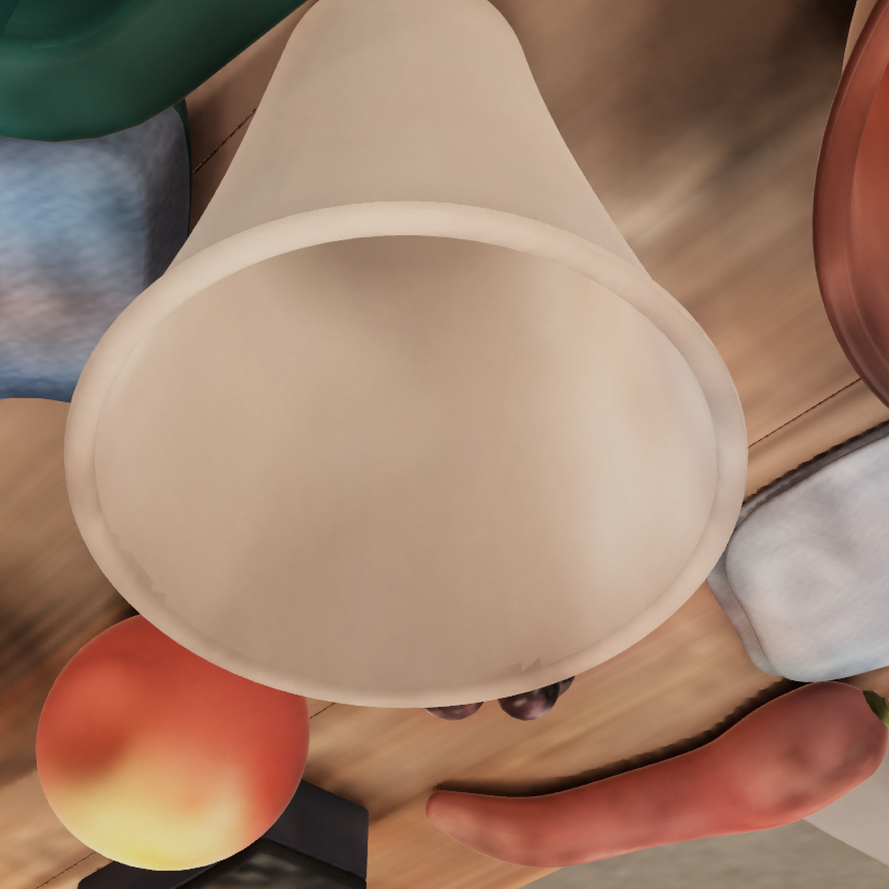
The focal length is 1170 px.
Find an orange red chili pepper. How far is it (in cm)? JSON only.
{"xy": [754, 759], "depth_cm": 36.6}
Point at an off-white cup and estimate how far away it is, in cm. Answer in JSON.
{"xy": [539, 471], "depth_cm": 19.6}
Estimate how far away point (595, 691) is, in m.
0.380
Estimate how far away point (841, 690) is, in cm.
36.1
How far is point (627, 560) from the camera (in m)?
0.175
